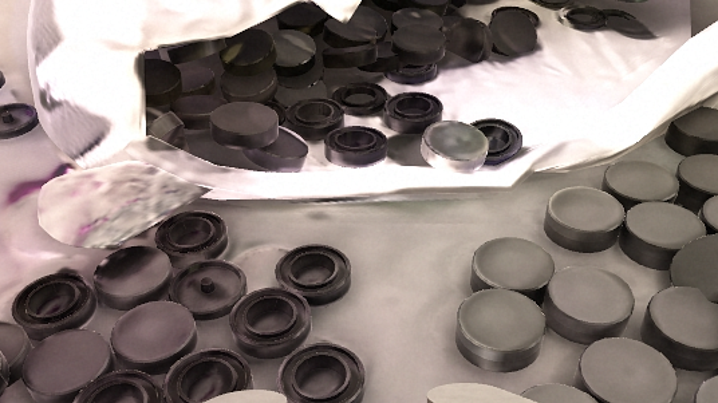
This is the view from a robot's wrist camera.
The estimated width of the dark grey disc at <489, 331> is 1.3 in.
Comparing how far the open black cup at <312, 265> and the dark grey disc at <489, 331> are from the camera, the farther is the open black cup.
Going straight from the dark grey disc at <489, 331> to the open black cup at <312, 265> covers 3.5 in.
